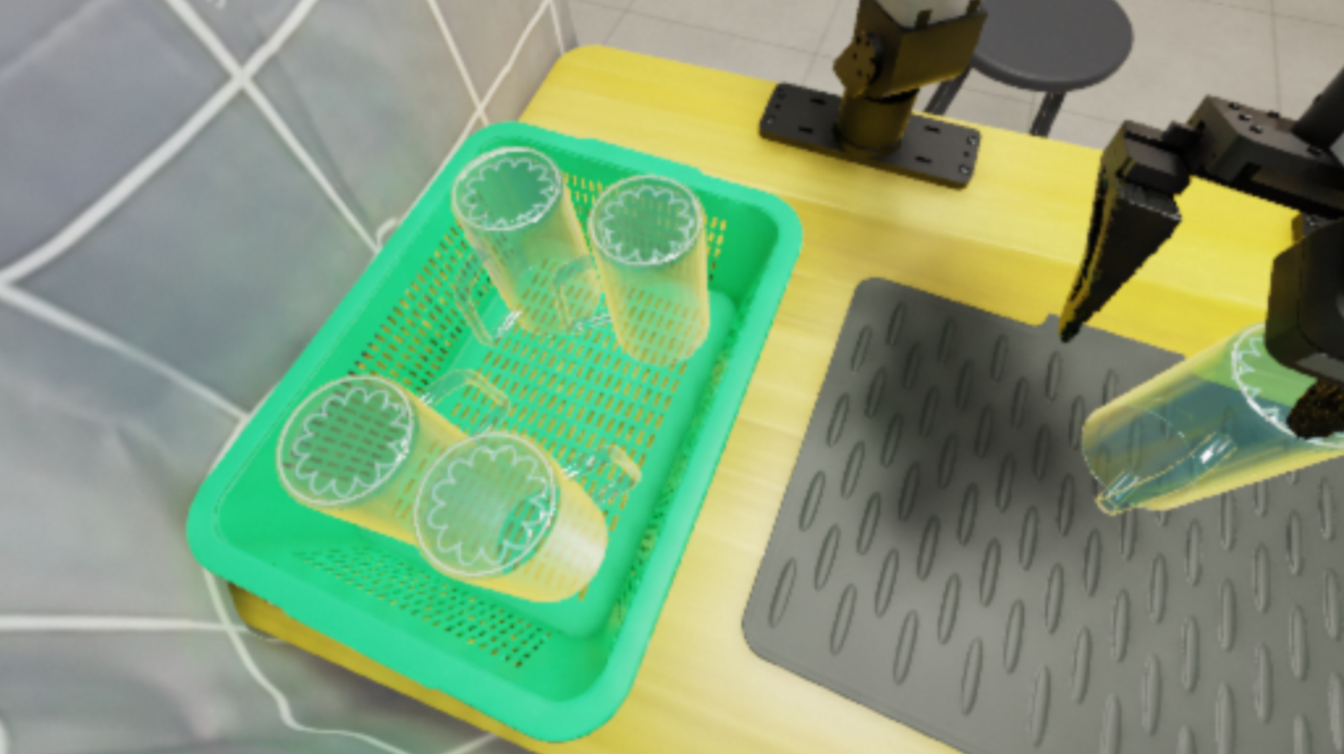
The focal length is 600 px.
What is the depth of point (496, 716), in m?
0.280
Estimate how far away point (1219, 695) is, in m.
0.355
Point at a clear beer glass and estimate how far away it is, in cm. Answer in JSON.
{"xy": [514, 532], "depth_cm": 28.0}
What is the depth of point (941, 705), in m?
0.357
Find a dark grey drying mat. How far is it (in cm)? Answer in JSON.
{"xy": [973, 624], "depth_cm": 37.6}
